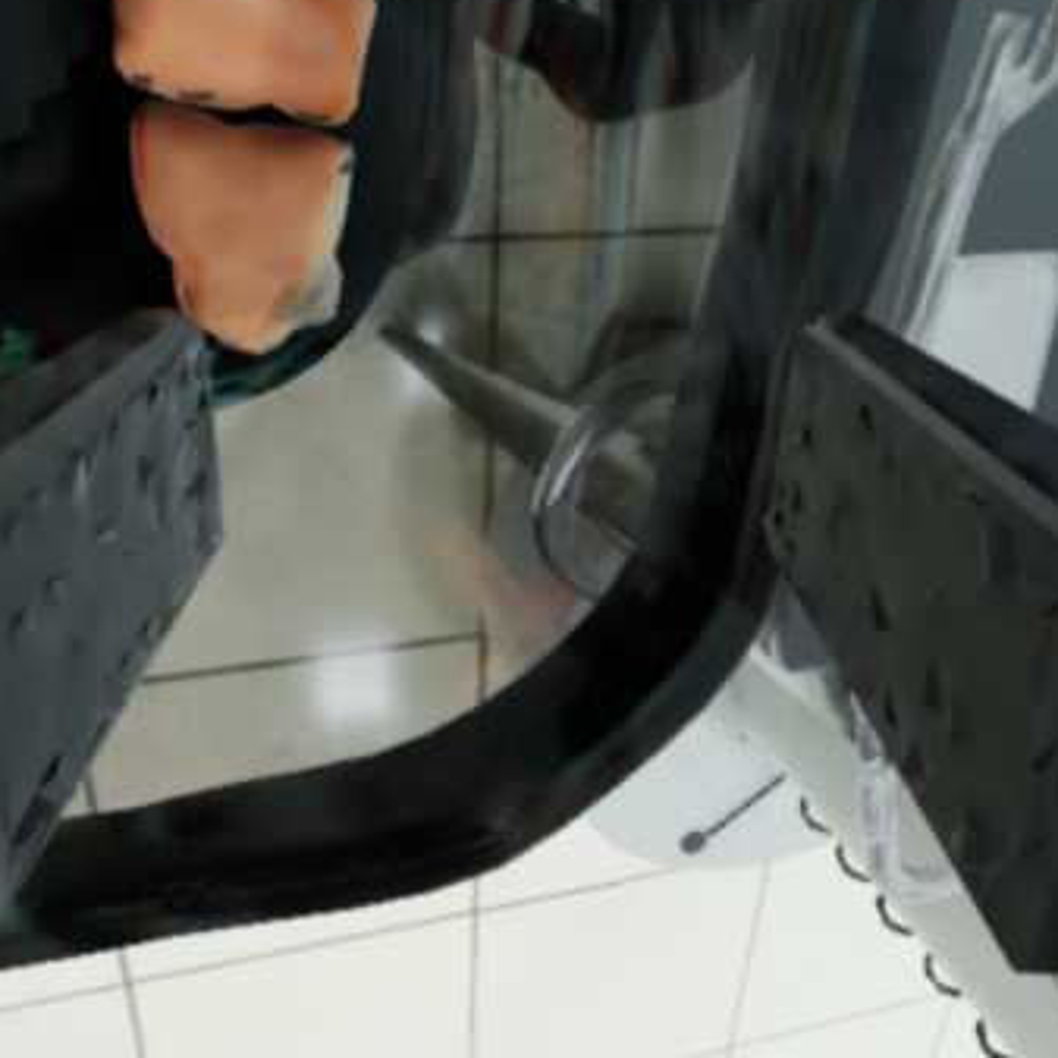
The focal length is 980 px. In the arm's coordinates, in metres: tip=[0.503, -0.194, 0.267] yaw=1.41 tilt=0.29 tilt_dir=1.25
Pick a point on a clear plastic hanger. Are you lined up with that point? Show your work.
Clear plastic hanger: at (962, 321)
Where the gripper would land: (279, 149)
Error right in the image: about 0.178 m
Error up in the image: about -0.039 m
Image right, in the arm's axes = (cos(yaw), sin(yaw)) = (cos(1.41), sin(1.41)) = (0.160, 0.987)
Image up, in the arm's axes = (-sin(yaw), cos(yaw)) = (-0.987, 0.160)
Move = error right * image right + error up * image up = 0.178 * (0.160, 0.987) + (-0.039) * (-0.987, 0.160) = (0.067, 0.169) m
Goal = tip + move = (0.503, -0.194) + (0.067, 0.169) = (0.570, -0.025) m
Length of the move = sqrt(0.067^2 + 0.169^2) = 0.182 m
Lined up (within 0.02 m)? 0.182 >= 0.02, so no
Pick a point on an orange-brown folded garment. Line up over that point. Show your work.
Orange-brown folded garment: at (249, 265)
Where the gripper would land: (279, 149)
Error right in the image: about -0.013 m
Error up in the image: about -0.033 m
Image right, in the arm's axes = (cos(yaw), sin(yaw)) = (cos(1.41), sin(1.41)) = (0.160, 0.987)
Image up, in the arm's axes = (-sin(yaw), cos(yaw)) = (-0.987, 0.160)
Move = error right * image right + error up * image up = -0.013 * (0.160, 0.987) + (-0.033) * (-0.987, 0.160) = (0.030, -0.018) m
Goal = tip + move = (0.503, -0.194) + (0.030, -0.018) = (0.533, -0.212) m
Length of the move = sqrt(0.030^2 + (-0.018)^2) = 0.035 m
Lined up before moving (within 0.02 m)? 0.035 >= 0.02, so no
